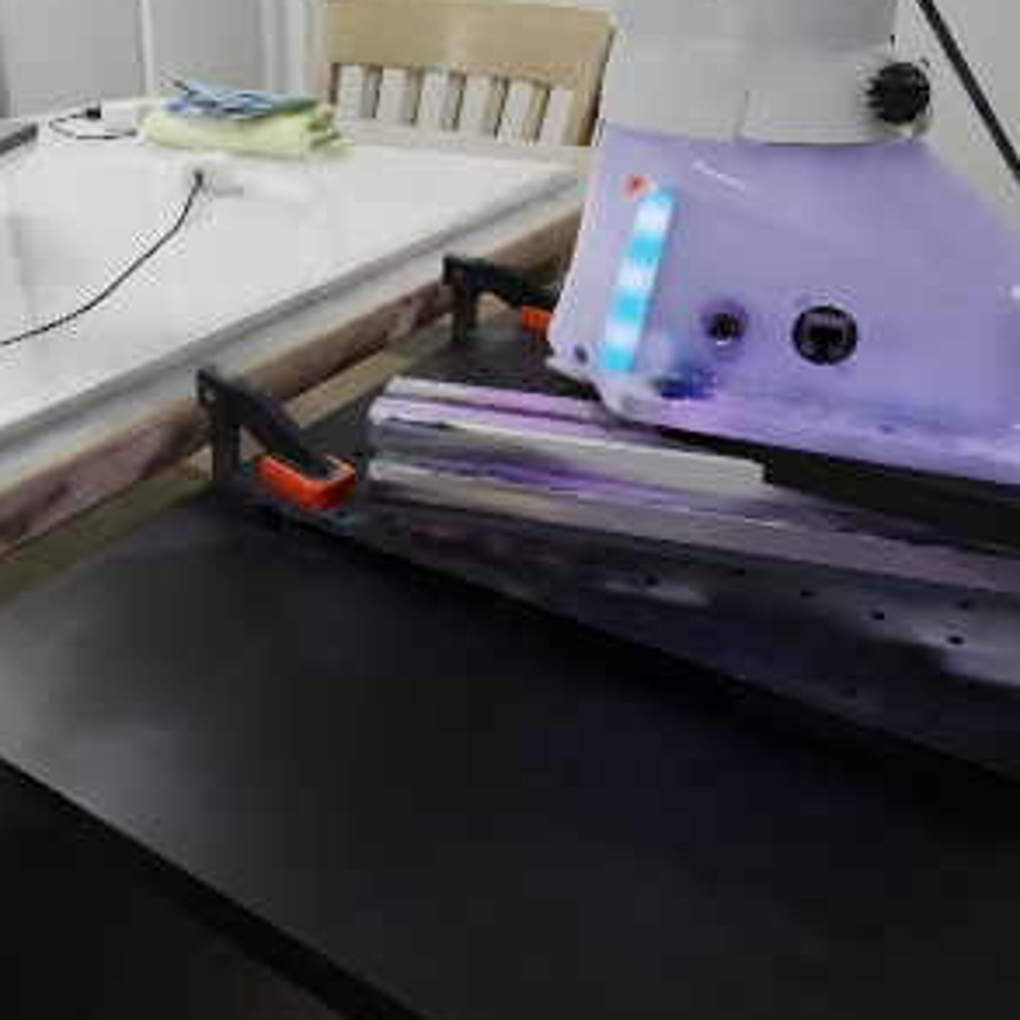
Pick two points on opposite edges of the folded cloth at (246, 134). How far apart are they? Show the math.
True size: about 20.8 cm
Opposite edges: (136, 134), (330, 134)
Size in pixels = 330 - 136 = 194 px
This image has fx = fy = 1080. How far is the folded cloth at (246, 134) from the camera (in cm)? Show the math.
Distance = focal length * true size / size in pixels = 1080 * 20.8 / 194 = 115.8 cm
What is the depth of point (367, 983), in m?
0.271
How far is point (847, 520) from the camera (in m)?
0.415
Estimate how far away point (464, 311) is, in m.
0.711
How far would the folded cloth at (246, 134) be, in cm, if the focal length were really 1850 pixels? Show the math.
Distance = focal length * true size / size in pixels = 1850 * 20.8 / 194 = 198.4 cm
